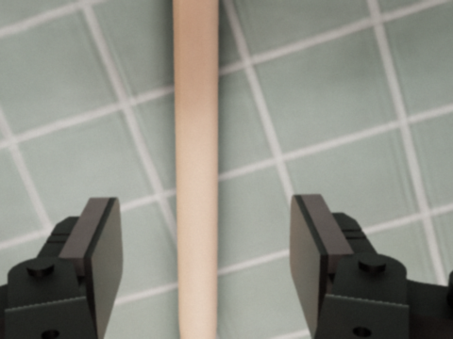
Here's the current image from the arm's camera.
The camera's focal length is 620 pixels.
Give me the in-plane correction for aiming the gripper at point (367,24).
A. 5.7 cm to the left; 4.5 cm up B. 5.7 cm to the left; 4.5 cm down C. 5.7 cm to the right; 4.5 cm down D. 5.7 cm to the right; 4.5 cm up
D. 5.7 cm to the right; 4.5 cm up
If you want to line up with point (387,47), is it a left or a right move?
A. left B. right
B. right
How far forward along the gripper's axis does point (387,47) sit relative to the gripper's fingertips?
A. 4.6 cm B. 8.3 cm
B. 8.3 cm
Give the vertical distance between the gripper's pointing direction and point (387,47) in the hand-mounted camera view.
A. 3.7 cm up B. 3.7 cm down
A. 3.7 cm up
How far forward of the tool tip is point (367,24), along the tool axis?
A. 5.0 cm B. 8.4 cm
B. 8.4 cm
